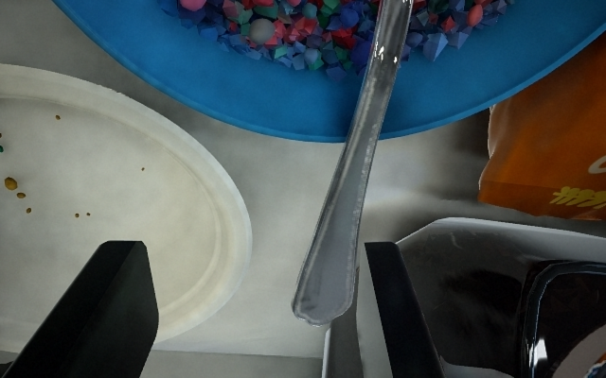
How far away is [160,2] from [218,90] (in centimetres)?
2.9

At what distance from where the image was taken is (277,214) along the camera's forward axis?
0.822ft

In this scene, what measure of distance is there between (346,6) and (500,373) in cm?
11.4

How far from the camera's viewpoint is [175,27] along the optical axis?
13.0 centimetres

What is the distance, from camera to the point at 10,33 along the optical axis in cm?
16.9

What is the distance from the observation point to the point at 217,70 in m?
0.134

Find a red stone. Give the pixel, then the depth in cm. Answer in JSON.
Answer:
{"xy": [474, 10], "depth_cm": 13.7}

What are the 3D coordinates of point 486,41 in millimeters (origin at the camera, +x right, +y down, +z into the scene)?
(59, -48, 144)

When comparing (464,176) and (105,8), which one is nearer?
(105,8)

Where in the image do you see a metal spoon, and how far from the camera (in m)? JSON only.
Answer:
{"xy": [333, 267], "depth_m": 0.164}

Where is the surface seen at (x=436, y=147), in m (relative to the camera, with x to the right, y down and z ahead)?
(0.070, -0.022, 0.234)

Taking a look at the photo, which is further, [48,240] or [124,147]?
[48,240]

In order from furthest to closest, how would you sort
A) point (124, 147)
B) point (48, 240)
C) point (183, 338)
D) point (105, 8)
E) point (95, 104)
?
point (183, 338) > point (48, 240) > point (124, 147) > point (95, 104) > point (105, 8)

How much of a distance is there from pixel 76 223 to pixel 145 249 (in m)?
0.176

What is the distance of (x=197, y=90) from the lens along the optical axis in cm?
12.8

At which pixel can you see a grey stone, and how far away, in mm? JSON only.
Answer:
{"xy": [262, 32], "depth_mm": 130}

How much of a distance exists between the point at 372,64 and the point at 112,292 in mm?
89

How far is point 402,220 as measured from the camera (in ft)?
0.880

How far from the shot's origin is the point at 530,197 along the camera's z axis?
0.633 ft

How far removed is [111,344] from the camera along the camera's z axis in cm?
6.8
